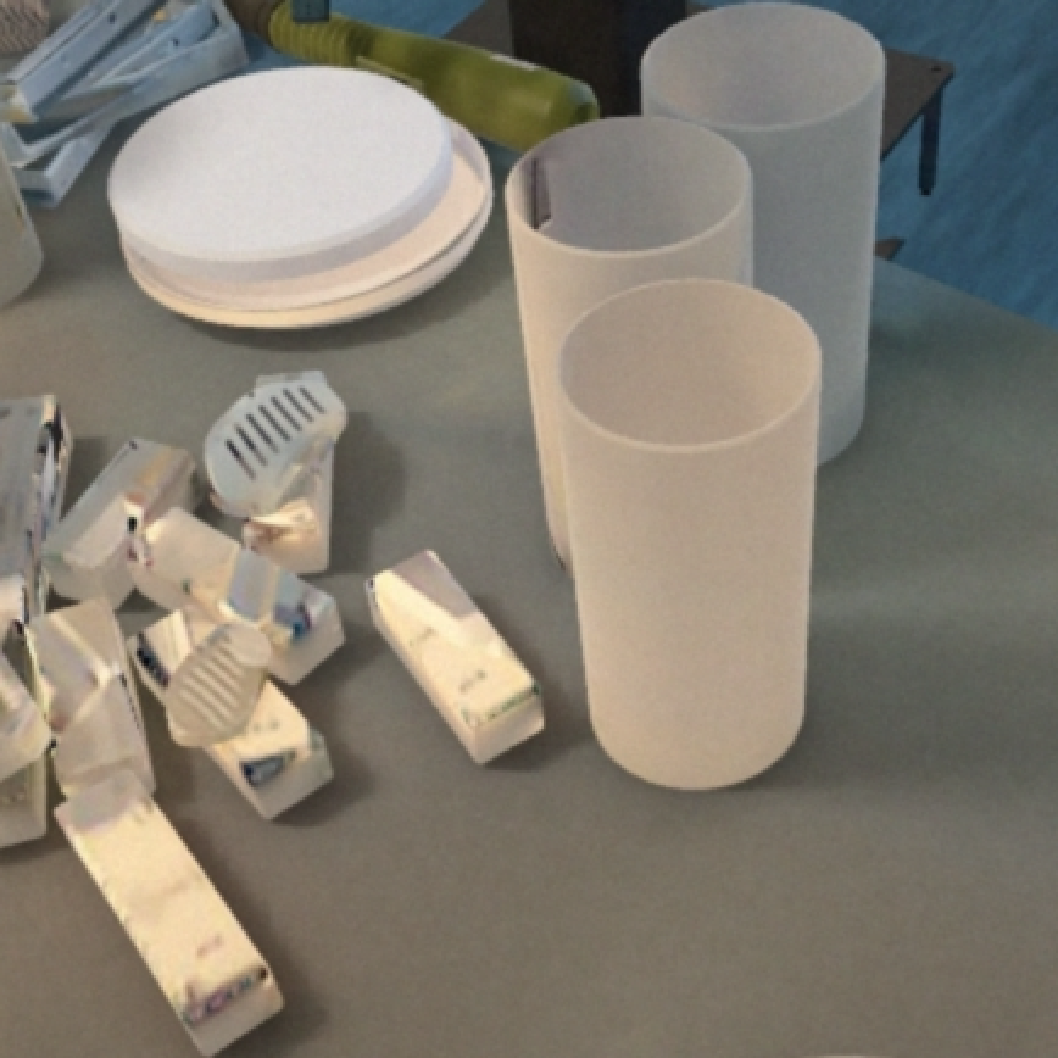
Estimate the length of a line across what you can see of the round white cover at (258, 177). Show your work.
Real span ≈ 16.7 cm
Opposite edges: (110, 202), (450, 146)
Apparent span = √((450 − 110)² + (202 − 146)²) = 345 px
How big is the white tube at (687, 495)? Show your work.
Real span ≈ 18.2 cm
Opposite edges: (687, 277), (687, 789)
Apparent span = 789 − 277 = 512 px
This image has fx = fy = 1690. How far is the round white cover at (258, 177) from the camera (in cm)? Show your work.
Depth = focal length × real span / apparent span = 1690 × 16.7 / 345 = 81.8 cm
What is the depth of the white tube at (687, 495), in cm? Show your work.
Depth = focal length × real span / apparent span = 1690 × 18.2 / 512 = 60.1 cm
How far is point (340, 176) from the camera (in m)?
0.818
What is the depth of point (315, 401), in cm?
71.9
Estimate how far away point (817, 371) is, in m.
0.502
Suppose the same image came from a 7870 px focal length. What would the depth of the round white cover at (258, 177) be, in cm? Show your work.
Depth = focal length × real span / apparent span = 7870 × 16.7 / 345 = 381.0 cm
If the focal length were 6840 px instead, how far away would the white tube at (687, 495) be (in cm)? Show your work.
Depth = focal length × real span / apparent span = 6840 × 18.2 / 512 = 243.1 cm
